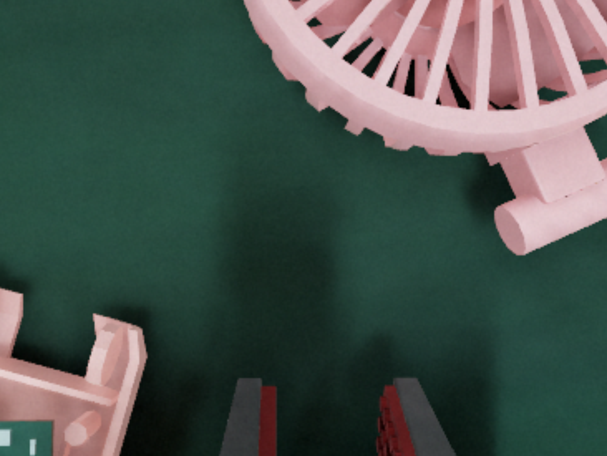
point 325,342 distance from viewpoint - 5.8 in
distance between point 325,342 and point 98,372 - 2.1 in
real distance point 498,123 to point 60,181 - 4.0 in
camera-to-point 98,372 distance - 4.9 in
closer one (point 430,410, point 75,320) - Point 430,410
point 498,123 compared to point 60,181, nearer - Point 498,123
